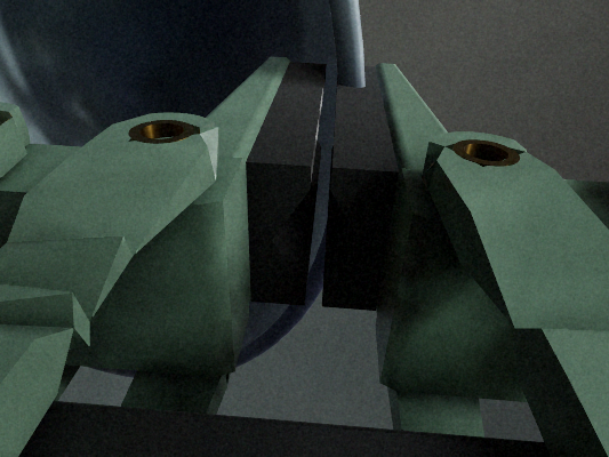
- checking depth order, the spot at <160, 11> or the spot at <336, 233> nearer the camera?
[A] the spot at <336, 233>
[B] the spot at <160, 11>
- A
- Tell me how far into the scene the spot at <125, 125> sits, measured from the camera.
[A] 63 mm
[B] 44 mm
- B
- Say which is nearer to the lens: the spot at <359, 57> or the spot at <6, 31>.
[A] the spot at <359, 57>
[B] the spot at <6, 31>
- A
